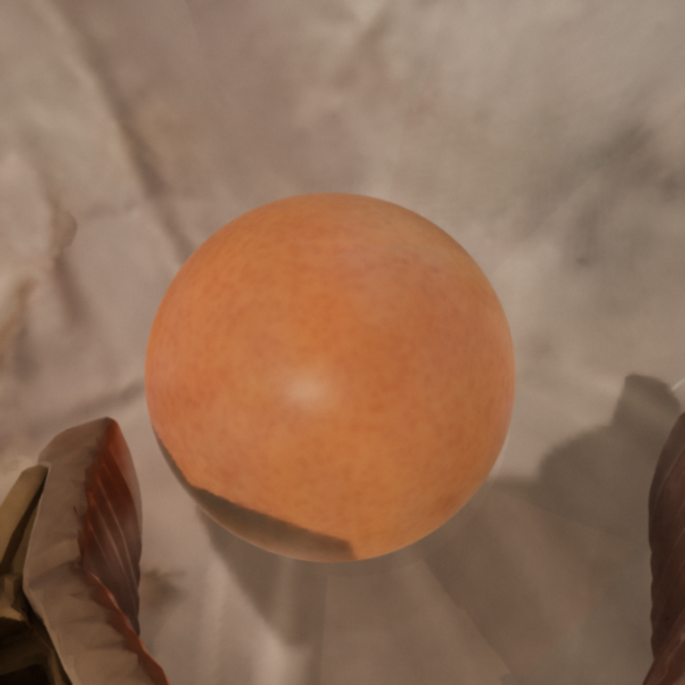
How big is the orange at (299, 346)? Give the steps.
Real size ≈ 7.6 cm
Endpoints: (199, 246), (462, 508)
Size in pixels = √((462 - 199)² + (508 - 246)²) = 371 px
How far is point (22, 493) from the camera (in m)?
0.110
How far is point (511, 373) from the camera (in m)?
0.137
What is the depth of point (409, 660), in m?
0.191
